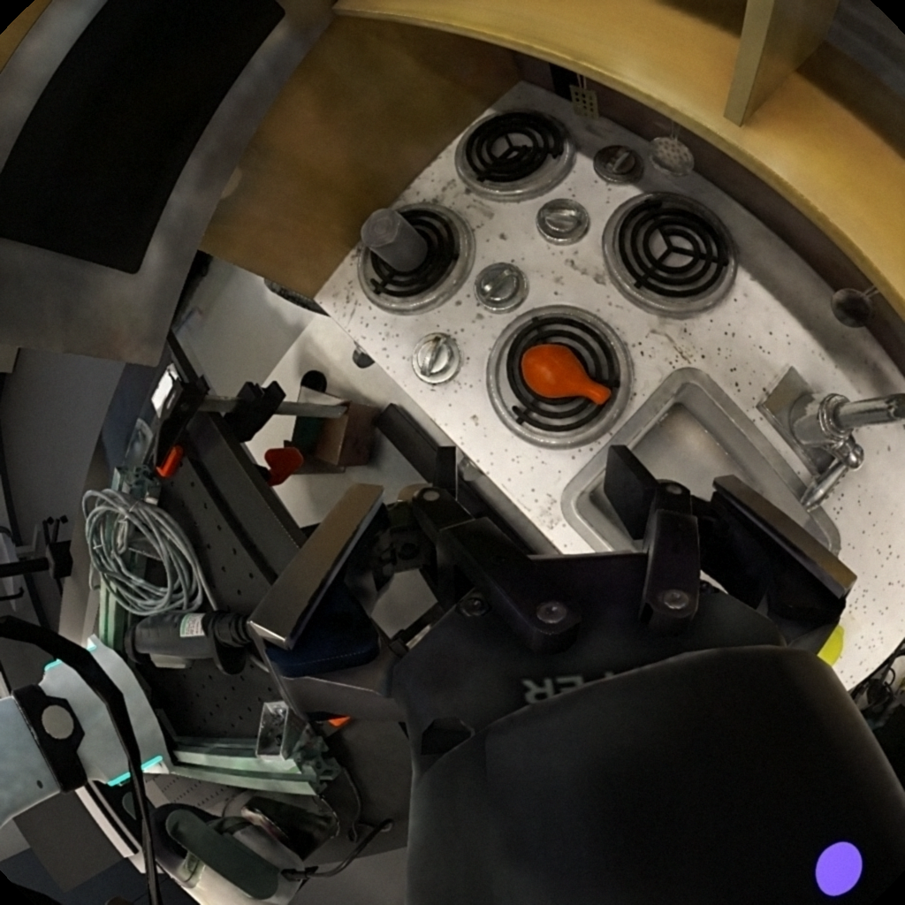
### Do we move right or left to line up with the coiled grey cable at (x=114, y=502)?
left

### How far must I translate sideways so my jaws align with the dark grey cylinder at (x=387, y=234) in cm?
left: 9.3

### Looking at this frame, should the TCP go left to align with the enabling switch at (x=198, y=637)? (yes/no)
yes

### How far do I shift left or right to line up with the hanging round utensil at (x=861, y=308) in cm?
right: 28.5

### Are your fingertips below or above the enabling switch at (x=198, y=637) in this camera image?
above

